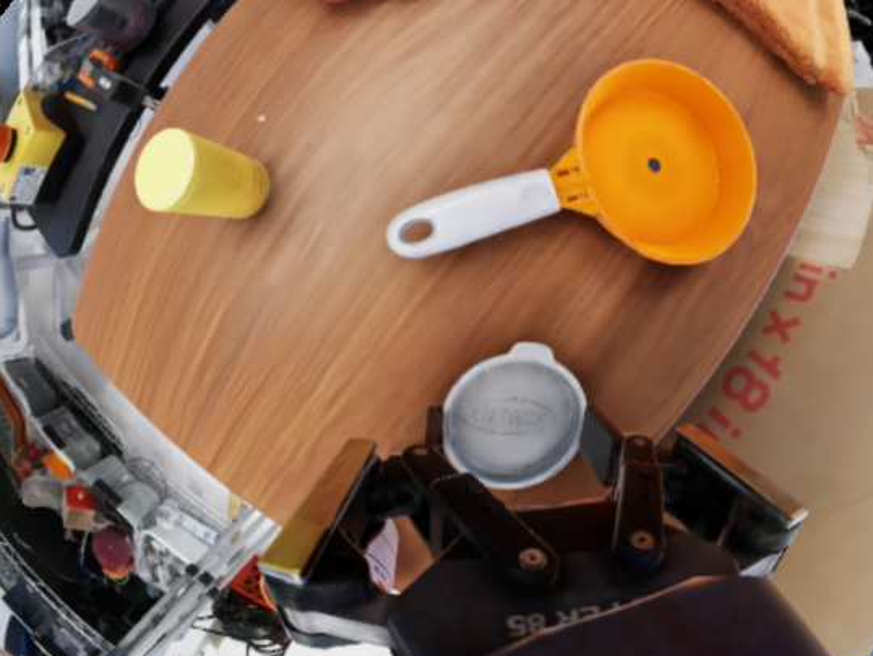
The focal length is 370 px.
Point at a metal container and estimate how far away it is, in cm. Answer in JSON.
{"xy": [528, 403], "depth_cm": 16.2}
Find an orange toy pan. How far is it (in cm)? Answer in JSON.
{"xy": [659, 174], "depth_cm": 14.2}
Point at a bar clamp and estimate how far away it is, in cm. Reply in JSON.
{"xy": [119, 93], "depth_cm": 14.2}
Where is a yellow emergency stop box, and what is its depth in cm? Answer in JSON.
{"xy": [44, 182], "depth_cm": 16.8}
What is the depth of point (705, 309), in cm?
16.4
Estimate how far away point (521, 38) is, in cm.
13.4
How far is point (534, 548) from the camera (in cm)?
6.9
